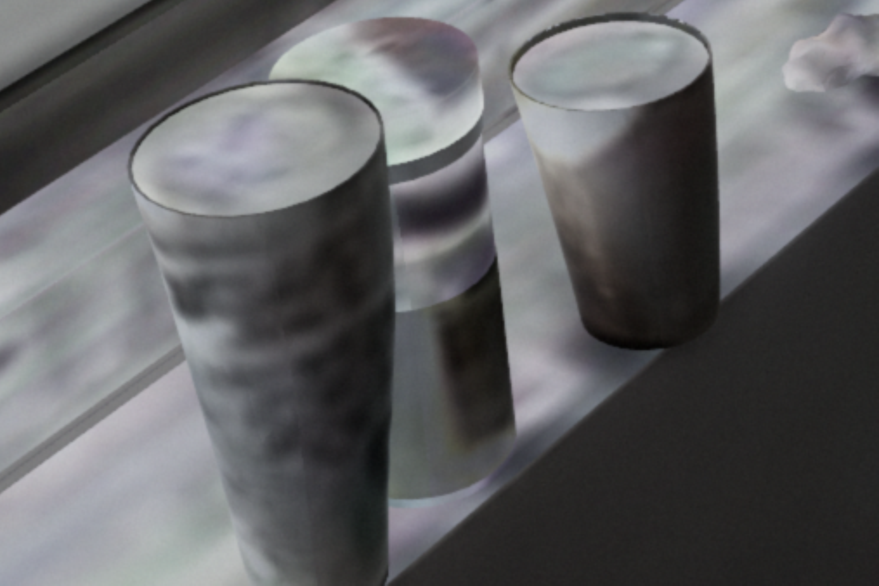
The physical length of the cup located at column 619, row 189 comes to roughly 12cm.
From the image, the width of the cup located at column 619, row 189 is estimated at 6cm.
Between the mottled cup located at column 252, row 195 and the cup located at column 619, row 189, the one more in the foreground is the mottled cup.
